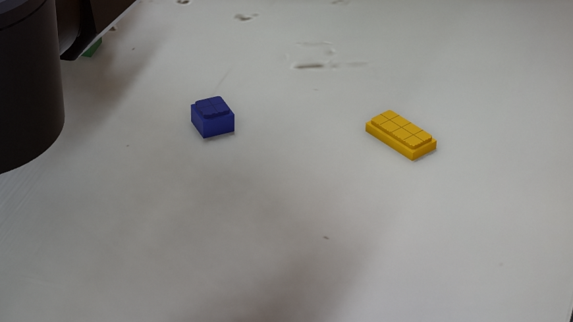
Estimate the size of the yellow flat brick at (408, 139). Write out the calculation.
Actual size ≈ 6.4 cm
Opposite edges: (373, 117), (428, 152)
Size in pixels = √((428 − 373)² + (152 − 117)²) = 65 px
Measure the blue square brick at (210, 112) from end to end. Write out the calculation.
Actual size ≈ 3.7 cm
Opposite edges: (207, 98), (216, 135)
Size in pixels = √((216 − 207)² + (135 − 98)²) = 38 px
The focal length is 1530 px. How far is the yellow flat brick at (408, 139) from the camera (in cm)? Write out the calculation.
Distance from the camera = focal length × actual size / size in pixels = 1530 × 6.4 / 65 = 150.6 cm
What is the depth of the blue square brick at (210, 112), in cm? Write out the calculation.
Distance from the camera = focal length × actual size / size in pixels = 1530 × 3.7 / 38 = 149.0 cm
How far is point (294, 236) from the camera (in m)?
1.318
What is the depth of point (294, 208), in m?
1.349
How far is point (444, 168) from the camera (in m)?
1.405
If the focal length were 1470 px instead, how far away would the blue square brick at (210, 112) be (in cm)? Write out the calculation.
Distance from the camera = focal length × actual size / size in pixels = 1470 × 3.7 / 38 = 143.1 cm
